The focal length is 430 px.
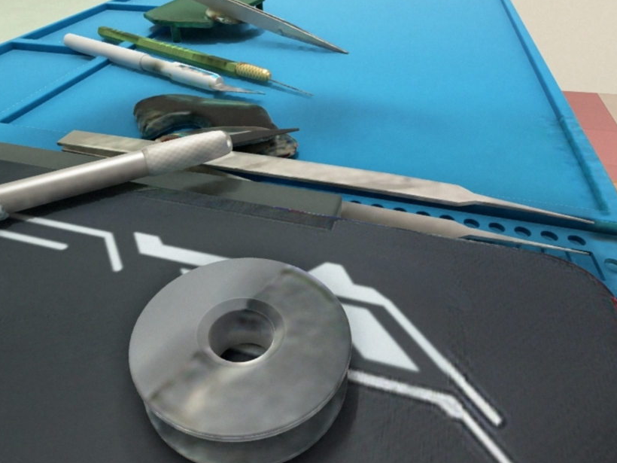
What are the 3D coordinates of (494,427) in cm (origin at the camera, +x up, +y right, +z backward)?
(-2.6, 2.4, -5.9)

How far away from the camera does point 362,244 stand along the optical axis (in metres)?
0.087

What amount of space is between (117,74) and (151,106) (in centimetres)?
6.2

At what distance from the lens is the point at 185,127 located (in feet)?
0.545

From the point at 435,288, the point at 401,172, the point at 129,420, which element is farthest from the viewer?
the point at 401,172

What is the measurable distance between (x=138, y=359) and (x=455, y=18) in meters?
0.304

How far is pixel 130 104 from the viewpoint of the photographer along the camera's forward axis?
18.3 cm

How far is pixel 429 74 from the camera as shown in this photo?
8.30 inches

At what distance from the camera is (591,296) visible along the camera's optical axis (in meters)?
0.077

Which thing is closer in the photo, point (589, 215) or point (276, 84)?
point (589, 215)

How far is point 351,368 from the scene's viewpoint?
6.5cm

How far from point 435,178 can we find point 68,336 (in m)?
0.112

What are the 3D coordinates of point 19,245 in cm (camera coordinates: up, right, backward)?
(-0.3, -5.9, -8.5)

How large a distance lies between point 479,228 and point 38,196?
0.110 metres

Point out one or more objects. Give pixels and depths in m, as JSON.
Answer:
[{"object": "silver craft knife", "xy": [5, 198], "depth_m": 0.088}, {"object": "steel tweezers", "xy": [440, 195], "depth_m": 0.111}, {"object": "grey spool", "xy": [254, 293], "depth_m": 0.064}, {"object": "fine tweezers", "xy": [285, 28], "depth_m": 0.238}]

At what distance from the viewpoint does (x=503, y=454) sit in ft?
0.185

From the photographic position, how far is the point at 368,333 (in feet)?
0.231

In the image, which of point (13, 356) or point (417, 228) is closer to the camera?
point (13, 356)
